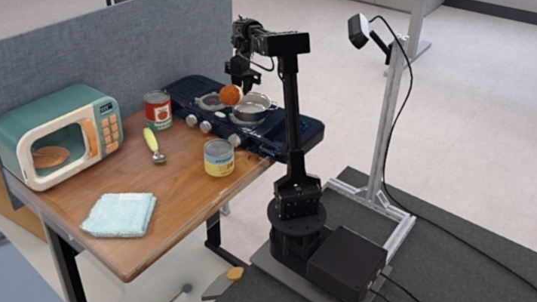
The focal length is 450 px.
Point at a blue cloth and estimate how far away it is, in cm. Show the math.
Position in the image: (118, 207)
Edge pixels: (87, 215), (151, 215)
Apparent span = 151 - 87 = 64 px
Actual span ~ 12.1 cm
Depth = focal length * actual span / apparent span = 450 * 12.1 / 64 = 85.1 cm
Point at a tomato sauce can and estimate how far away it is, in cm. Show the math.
Position in the image: (161, 107)
Edge pixels: (155, 91), (160, 131)
Apparent span = sqrt((160 - 155)**2 + (131 - 91)**2) = 40 px
Actual span ~ 10.3 cm
Depth = focal length * actual span / apparent span = 450 * 10.3 / 40 = 115.9 cm
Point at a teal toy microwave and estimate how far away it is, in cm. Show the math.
Position in the image: (74, 127)
Edge pixels: (44, 96), (76, 172)
Apparent span = sqrt((76 - 44)**2 + (172 - 96)**2) = 82 px
Actual span ~ 18.0 cm
Depth = focal length * actual span / apparent span = 450 * 18.0 / 82 = 98.8 cm
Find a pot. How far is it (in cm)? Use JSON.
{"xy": [249, 109], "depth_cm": 113.3}
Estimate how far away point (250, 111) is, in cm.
112.4
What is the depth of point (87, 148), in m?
1.001
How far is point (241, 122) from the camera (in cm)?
109.3
